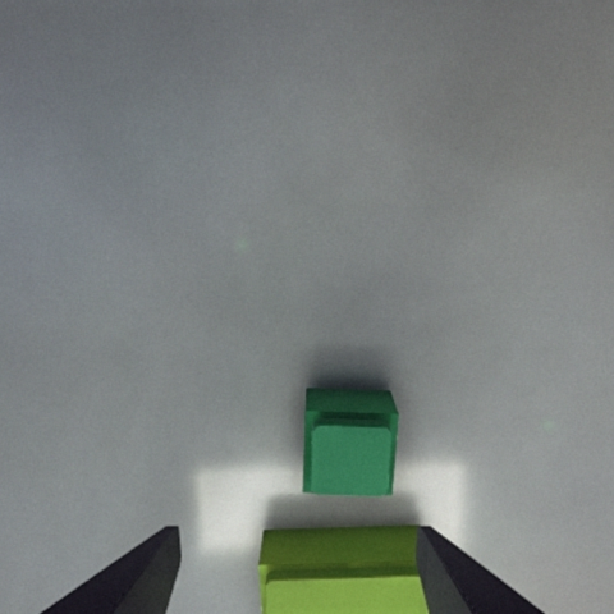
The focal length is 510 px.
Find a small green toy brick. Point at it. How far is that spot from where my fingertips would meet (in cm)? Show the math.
Where the fingertips would meet: pixel (298, 541), depth ≈ 11.4 cm
Small green toy brick: pixel (352, 426), depth ≈ 16.5 cm
Forward = object depth − fingertip depth = 16.5 − 11.4 = 5.1 cm
Right of the fingertips ≈ 1.6 cm
Down from the fingertips ≈ -1.4 cm
Distance = √(forward² + right² + down²) = √(5.1² + 1.6² + (-1.4)²) = 5.5 cm
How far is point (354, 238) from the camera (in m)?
0.174
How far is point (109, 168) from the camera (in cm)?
16.8
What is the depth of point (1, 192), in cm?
17.0
